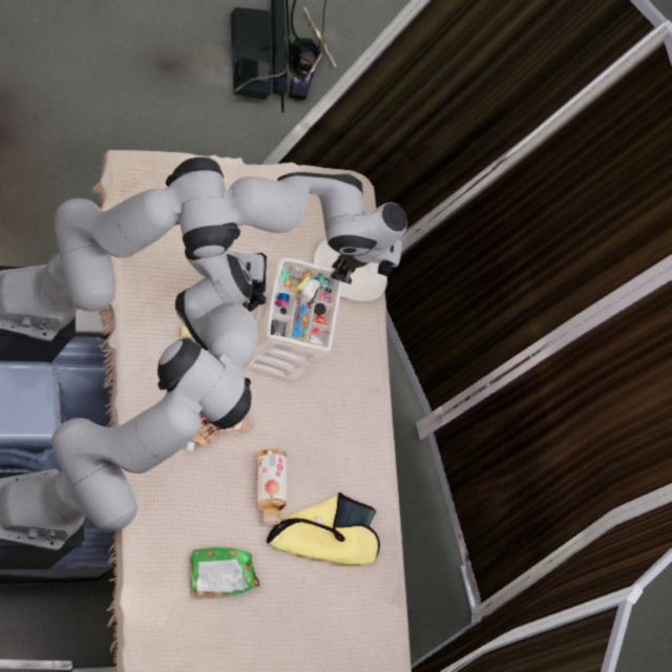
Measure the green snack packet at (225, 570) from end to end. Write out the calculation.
Real size ≈ 15.4 cm
Edge pixels: (190, 572), (254, 570)
Apparent size = √((254 − 190)² + (572 − 570)²) = 64 px
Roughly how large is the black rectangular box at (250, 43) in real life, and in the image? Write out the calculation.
Real size ≈ 28.7 cm
Edge pixels: (249, 8), (252, 97)
Apparent size = √((252 − 249)² + (97 − 8)²) = 89 px
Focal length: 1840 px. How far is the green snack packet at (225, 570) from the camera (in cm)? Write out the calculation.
Depth = focal length × real size / apparent size = 1840 × 15.4 / 64 = 442.8 cm
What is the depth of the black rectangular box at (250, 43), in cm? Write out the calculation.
Depth = focal length × real size / apparent size = 1840 × 28.7 / 89 = 593.3 cm
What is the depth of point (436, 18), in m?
4.514
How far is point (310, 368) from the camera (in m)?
4.592
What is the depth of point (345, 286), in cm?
470.0
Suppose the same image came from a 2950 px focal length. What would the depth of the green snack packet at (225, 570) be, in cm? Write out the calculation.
Depth = focal length × real size / apparent size = 2950 × 15.4 / 64 = 709.8 cm
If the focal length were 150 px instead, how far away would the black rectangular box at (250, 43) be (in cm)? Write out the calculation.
Depth = focal length × real size / apparent size = 150 × 28.7 / 89 = 48.4 cm
